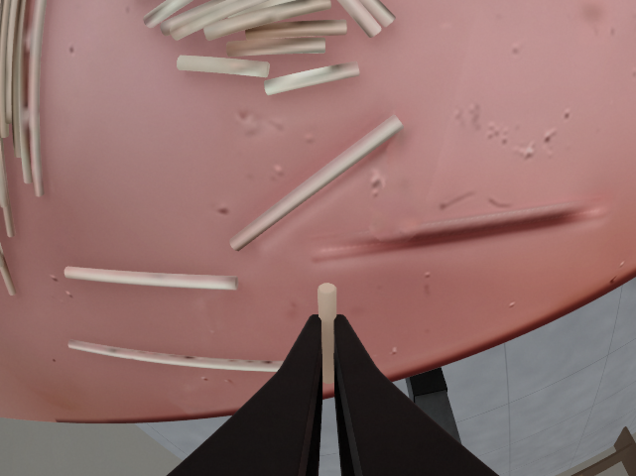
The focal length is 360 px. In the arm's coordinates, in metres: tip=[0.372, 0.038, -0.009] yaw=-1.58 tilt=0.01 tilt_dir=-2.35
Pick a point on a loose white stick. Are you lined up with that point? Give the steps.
Loose white stick: pixel (133, 276)
Where the gripper would land: (326, 259)
Error right in the image ≈ -0.083 m
Error up in the image ≈ -0.008 m
Image right, in the arm's axes = (cos(yaw), sin(yaw)) = (cos(-1.58), sin(-1.58)) = (-0.009, -1.000)
Image up, in the arm's axes = (-sin(yaw), cos(yaw)) = (1.000, -0.009)
Move = error right * image right + error up * image up = -0.083 * (-0.009, -1.000) + (-0.008) * (1.000, -0.009) = (-0.007, 0.083) m
New position = tip + move = (0.372, 0.038) + (-0.007, 0.083) = (0.365, 0.121) m
Distance to move = sqrt((-0.007)^2 + 0.083^2) = 0.083 m
Lined up (within 0.02 m)? 0.083 >= 0.02, so no
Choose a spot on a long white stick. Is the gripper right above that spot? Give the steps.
Long white stick: pixel (120, 352)
Where the gripper would land: (326, 259)
Error right in the image ≈ -0.110 m
Error up in the image ≈ -0.062 m
Image right, in the arm's axes = (cos(yaw), sin(yaw)) = (cos(-1.58), sin(-1.58)) = (-0.009, -1.000)
Image up, in the arm's axes = (-sin(yaw), cos(yaw)) = (1.000, -0.009)
Move = error right * image right + error up * image up = -0.110 * (-0.009, -1.000) + (-0.062) * (1.000, -0.009) = (-0.061, 0.111) m
New position = tip + move = (0.372, 0.038) + (-0.061, 0.111) = (0.311, 0.149) m
Distance to move = sqrt((-0.061)^2 + 0.111^2) = 0.127 m
Lined up (within 0.02 m)? 0.127 >= 0.02, so no
